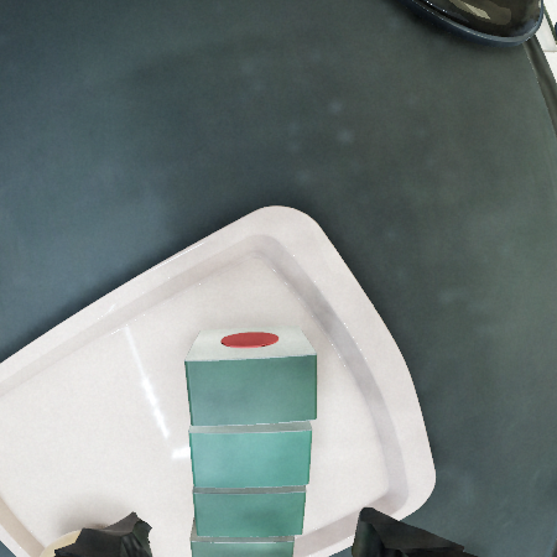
The scene depth at the surface at column 206, row 474 is 9.8 cm.
The estimated depth of the surface at column 131, row 286 from the camera is 11.7 cm.
In camera coordinates, the surface at column 475, row 61 has a depth of 13.5 cm.
Relative to the camera, the surface at column 306, row 151 sits at a depth of 13.2 cm.
The photo places the surface at column 160, row 318 at a depth of 13.0 cm.
Measured from the camera, the surface at column 467, row 232 is 14.1 cm away.
Measured from the camera, the surface at column 263, row 66 is 12.8 cm away.
